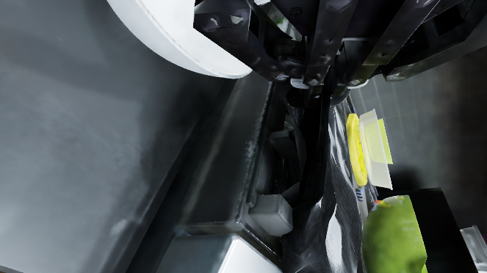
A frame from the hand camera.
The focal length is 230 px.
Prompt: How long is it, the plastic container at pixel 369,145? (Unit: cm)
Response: 17.5

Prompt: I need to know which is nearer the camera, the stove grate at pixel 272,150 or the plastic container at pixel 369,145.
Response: stove grate

